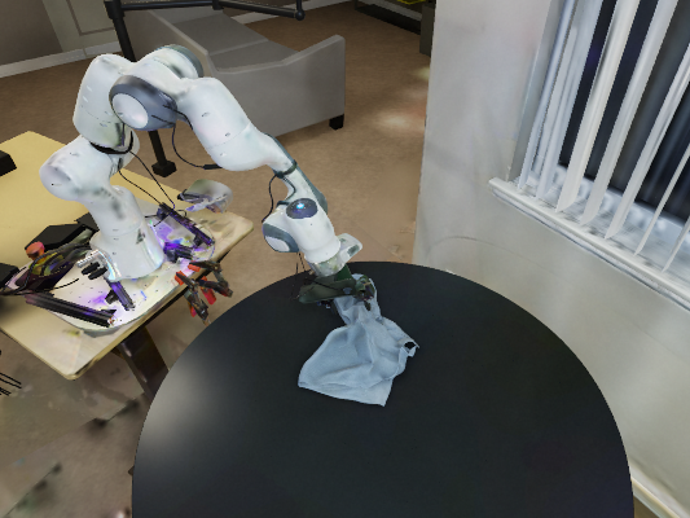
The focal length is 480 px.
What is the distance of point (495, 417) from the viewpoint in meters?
1.094

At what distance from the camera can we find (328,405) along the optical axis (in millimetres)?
1132

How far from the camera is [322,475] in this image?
101.4cm

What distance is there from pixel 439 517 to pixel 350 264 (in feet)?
2.444

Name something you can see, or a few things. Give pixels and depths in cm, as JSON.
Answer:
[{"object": "light blue cloth", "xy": [351, 365], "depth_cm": 119.5}]

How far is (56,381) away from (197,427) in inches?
52.18

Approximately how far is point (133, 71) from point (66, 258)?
0.682 metres

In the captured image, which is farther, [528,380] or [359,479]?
[528,380]

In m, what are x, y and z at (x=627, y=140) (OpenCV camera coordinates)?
(0.784, -0.328, 1.313)

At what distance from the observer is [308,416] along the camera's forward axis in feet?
3.657

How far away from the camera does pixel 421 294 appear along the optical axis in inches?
54.37

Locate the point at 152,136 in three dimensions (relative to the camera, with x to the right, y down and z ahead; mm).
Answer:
(-665, -423, 1709)

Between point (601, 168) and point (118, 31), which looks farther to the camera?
point (118, 31)

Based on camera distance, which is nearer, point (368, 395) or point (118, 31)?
point (368, 395)

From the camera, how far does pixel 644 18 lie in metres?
1.155

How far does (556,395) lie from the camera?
112.9 centimetres

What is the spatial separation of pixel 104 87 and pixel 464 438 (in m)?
1.033

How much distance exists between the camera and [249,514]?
964mm
